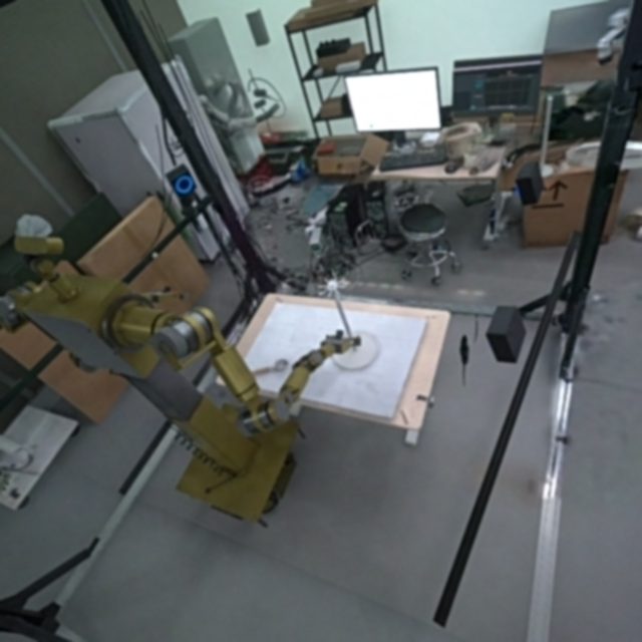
Tell me if the white board at (360, 390) is farther away than the stool at (427, 221).
A) No B) Yes
=> A)
Is the spot at (70, 272) nearer to the point the photo was taken from than the white stand at (369, 353)?
A) Yes B) No
=> B)
What depth does the camera see the spot at (292, 250) at?
A) 6.4 feet B) 3.5 feet C) 1.9 feet D) 11.6 feet
=> D)
What's the distance between the white stand at (369, 353) and the stool at (427, 221)?
A) 18.6 feet B) 40.5 feet C) 8.5 feet D) 3.9 feet
=> D)
